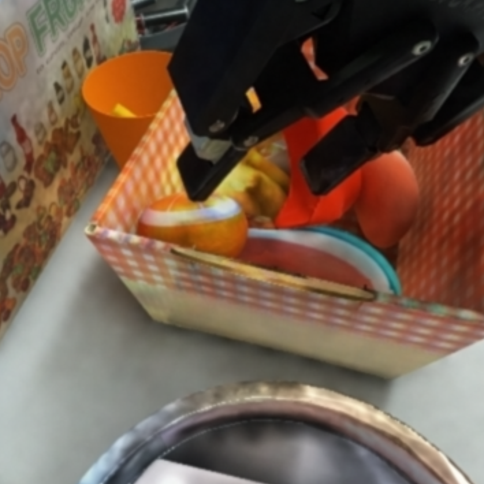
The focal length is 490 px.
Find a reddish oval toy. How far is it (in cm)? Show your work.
Pixel: (394, 193)
Endpoints: (355, 210), (418, 189)
Size in pixels = √((418 - 355)² + (210 - 189)²) = 66 px
Actual size ≈ 4.1 cm
Depth = focal length · actual size / size in pixels = 490 · 4.1 / 66 = 30.4 cm
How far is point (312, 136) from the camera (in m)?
0.313
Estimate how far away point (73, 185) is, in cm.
35.4
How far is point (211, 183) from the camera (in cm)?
19.0
